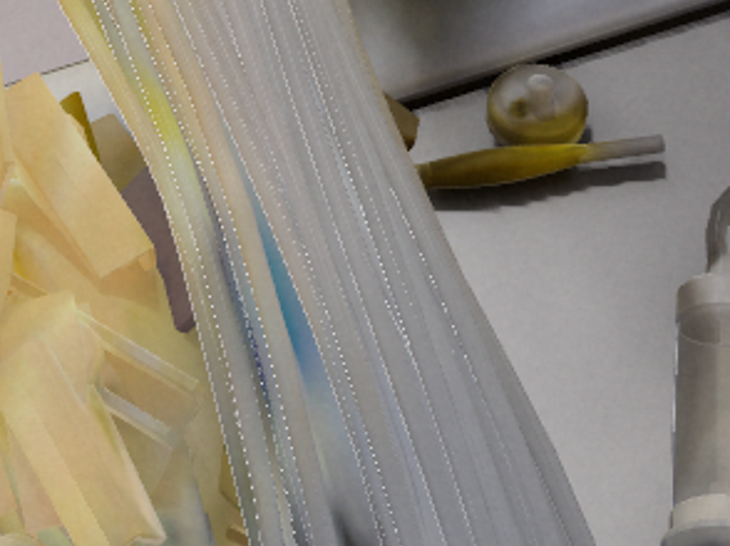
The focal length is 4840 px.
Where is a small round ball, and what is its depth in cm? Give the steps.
Position in the image: (520, 102)
Endpoints: (486, 105), (588, 105)
Apparent size = 588 - 486 = 102 px
True size ≈ 1.7 cm
Distance = focal length · true size / apparent size = 4840 · 1.7 / 102 = 80.7 cm
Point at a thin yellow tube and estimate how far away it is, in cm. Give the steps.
Position in the image: (482, 162)
Endpoints: (432, 175), (665, 142)
Apparent size = √((665 - 432)² + (175 - 142)²) = 235 px
True size ≈ 4.0 cm
Distance = focal length · true size / apparent size = 4840 · 4.0 / 235 = 82.4 cm
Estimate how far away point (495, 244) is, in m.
0.802
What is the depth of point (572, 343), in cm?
79.0
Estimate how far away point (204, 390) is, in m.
0.720
